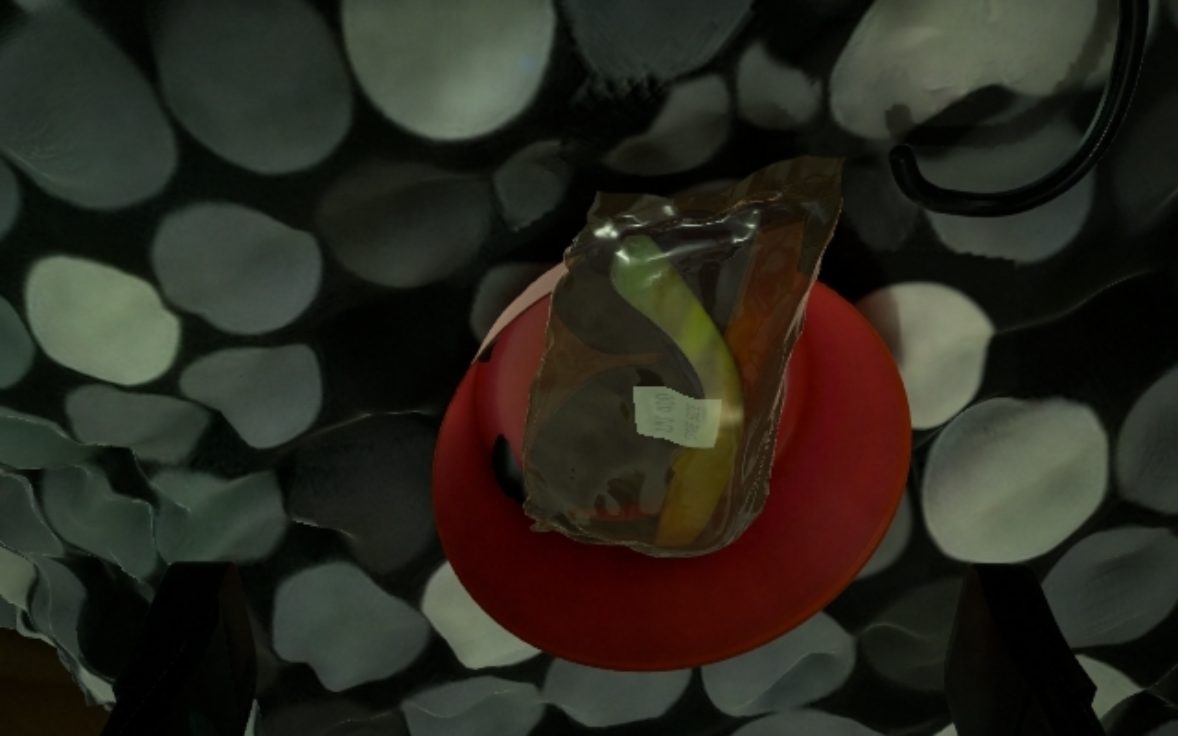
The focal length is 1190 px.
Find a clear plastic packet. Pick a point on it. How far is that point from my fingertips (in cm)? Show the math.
Where the fingertips would meet: at (600, 542), depth ~ 15.4 cm
Clear plastic packet: at (685, 345), depth ~ 25.2 cm
Forward = object depth - fingertip depth = 25.2 - 15.4 = 9.8 cm
Right of the fingertips ~ 1.9 cm
Down from the fingertips ~ -2.7 cm
Total distance = sqrt(forward**2 + right**2 + down**2) = sqrt(9.8**2 + 1.9**2 + (-2.7)**2) = 10.3 cm
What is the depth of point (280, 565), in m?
0.37
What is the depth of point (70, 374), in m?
0.32
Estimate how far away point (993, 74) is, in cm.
27.1
